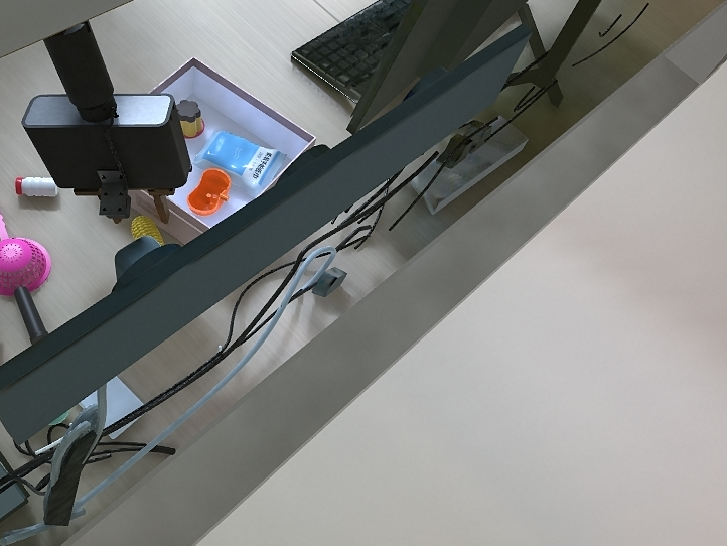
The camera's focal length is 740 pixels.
Ranking the black tube at [27, 308] and the blue tissue pack at [234, 155] by distance from the camera, which comes out farther? blue tissue pack
Ranking pixel [211, 225] and pixel [153, 173] by distance from the camera, which comes out farther? pixel [211, 225]
Ranking pixel [406, 7] and pixel [3, 224] by distance from the camera, which comes out farther? pixel [406, 7]
What's the depth to pixel [123, 193]? Give it in meters. No need to be exact. 0.75
What is the distance between the camera and pixel [403, 60]? Give it in meters. No need to be exact. 0.84
Please verify whether the lens is less than 2 m from pixel [307, 248]. yep
How far is pixel [3, 224] away from the black tube at [27, 308]? Give it in meters. No need to be exact. 0.12
